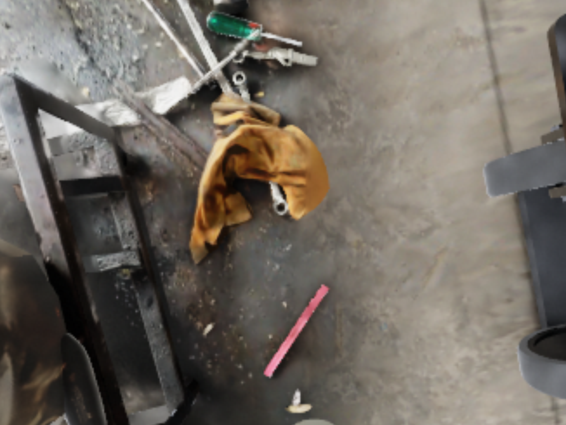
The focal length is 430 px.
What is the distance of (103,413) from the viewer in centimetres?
38.6

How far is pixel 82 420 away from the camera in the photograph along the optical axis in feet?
1.20

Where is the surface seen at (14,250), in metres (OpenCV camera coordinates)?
(-0.228, 0.037, 0.380)

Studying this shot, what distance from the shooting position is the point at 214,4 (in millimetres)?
642

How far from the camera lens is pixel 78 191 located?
577 mm

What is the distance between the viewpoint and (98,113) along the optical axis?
66.0 centimetres

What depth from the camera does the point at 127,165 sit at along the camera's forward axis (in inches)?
24.23

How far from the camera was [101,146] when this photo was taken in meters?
0.59

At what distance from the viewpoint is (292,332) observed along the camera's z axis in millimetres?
623

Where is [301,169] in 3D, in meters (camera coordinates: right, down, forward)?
(0.030, -0.057, 0.633)

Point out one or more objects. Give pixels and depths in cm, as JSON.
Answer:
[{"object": "black metal engine stand", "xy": [49, 215], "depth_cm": 40.8}, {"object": "orange rag", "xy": [296, 169], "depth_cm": 63.2}]
